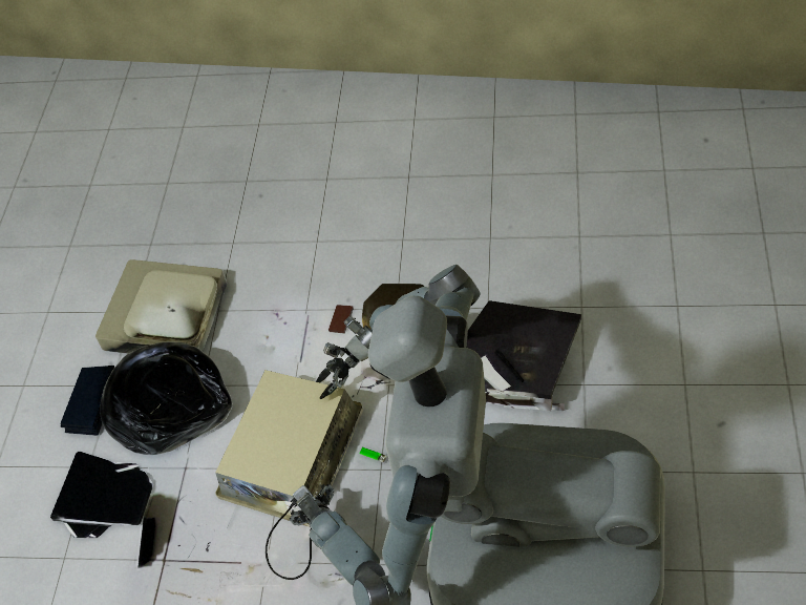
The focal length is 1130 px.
* **the black plastic bag at <124, 411> width estimate:** 0.39 m
* **the black flat panel at <110, 492> breadth:** 0.20 m
* **the cream rounded-square block at <170, 314> observed depth:** 3.68 m
* **range to the dark flat-topped table at <531, 354>:** 3.43 m
